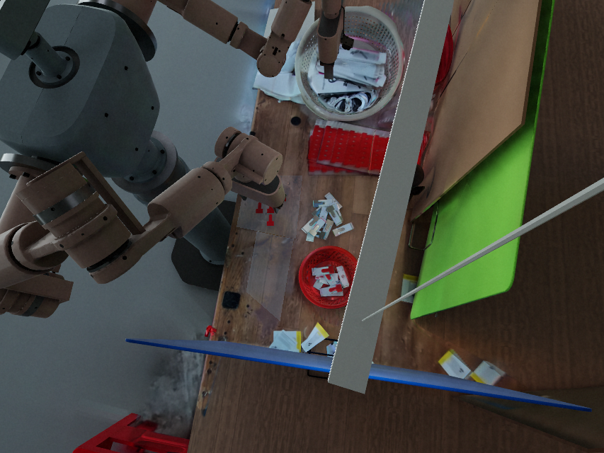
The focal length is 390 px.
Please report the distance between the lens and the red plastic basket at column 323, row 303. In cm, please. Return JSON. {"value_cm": 106.2}
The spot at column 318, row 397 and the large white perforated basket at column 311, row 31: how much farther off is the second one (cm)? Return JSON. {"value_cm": 17.1}
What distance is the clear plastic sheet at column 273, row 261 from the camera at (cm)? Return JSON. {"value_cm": 115.2}
